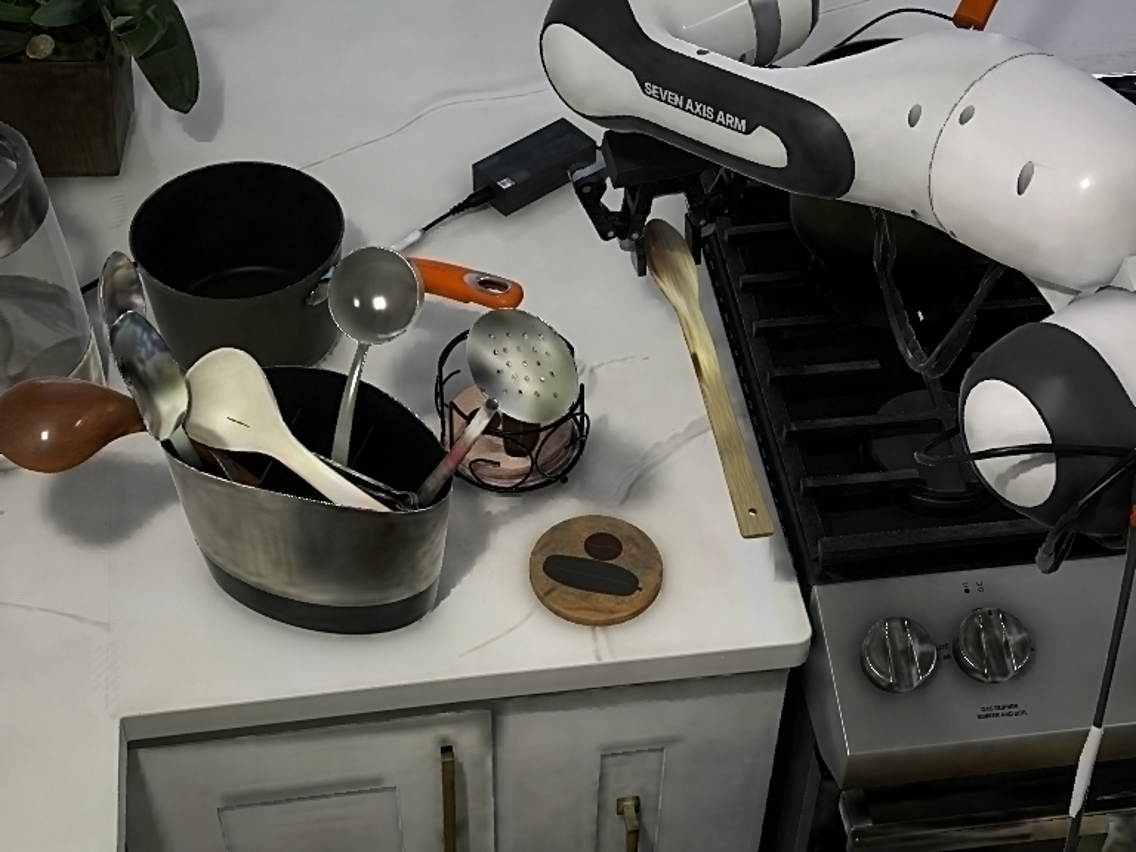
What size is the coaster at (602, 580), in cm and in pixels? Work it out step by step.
Real size ≈ 9.9 cm
Edges: (529, 570), (662, 570)
Size in pixels = 662 - 529 = 133 px
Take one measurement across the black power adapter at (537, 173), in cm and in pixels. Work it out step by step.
Real size ≈ 5.6 cm
Edges: (520, 139), (548, 193)
Size in pixels = sqrt((548 - 520)^2 + (193 - 139)^2) = 61 px
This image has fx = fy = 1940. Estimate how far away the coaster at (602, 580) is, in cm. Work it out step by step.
Distance from the camera = focal length * real size / size in pixels = 1940 * 9.9 / 133 = 144.4 cm
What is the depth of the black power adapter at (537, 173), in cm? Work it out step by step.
Distance from the camera = focal length * real size / size in pixels = 1940 * 5.6 / 61 = 178.1 cm
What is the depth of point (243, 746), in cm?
142.6
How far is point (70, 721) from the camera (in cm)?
135.7
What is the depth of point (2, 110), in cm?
169.5
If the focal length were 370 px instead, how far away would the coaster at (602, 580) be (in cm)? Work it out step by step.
Distance from the camera = focal length * real size / size in pixels = 370 * 9.9 / 133 = 27.5 cm
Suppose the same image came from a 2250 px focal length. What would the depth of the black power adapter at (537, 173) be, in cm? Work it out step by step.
Distance from the camera = focal length * real size / size in pixels = 2250 * 5.6 / 61 = 206.6 cm
